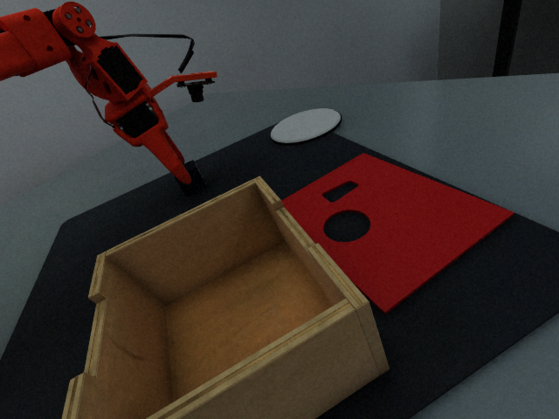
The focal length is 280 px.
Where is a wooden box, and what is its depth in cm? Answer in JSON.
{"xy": [249, 337], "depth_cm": 17.6}
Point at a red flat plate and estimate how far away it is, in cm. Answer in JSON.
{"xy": [397, 252], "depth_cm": 19.5}
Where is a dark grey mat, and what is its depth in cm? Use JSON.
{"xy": [485, 287], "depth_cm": 16.3}
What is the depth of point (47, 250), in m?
0.359
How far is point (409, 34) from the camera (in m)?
1.620
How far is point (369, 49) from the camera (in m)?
1.372
